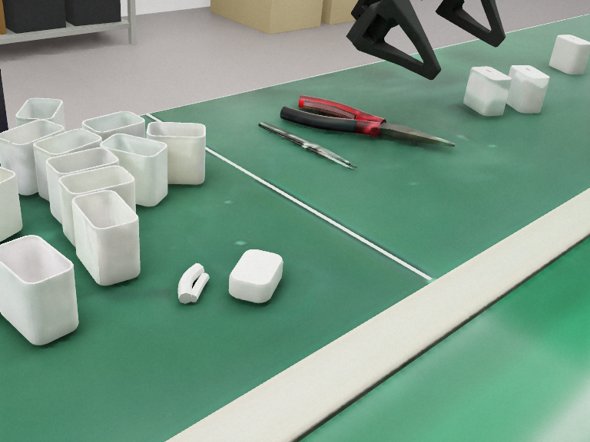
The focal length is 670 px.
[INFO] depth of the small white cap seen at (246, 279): 410 mm
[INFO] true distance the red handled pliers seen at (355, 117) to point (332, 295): 295 mm
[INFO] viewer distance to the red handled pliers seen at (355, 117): 680 mm
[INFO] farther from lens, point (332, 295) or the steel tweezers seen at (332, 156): the steel tweezers seen at (332, 156)
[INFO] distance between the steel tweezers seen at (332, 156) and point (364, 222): 111 mm
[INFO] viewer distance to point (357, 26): 594 mm
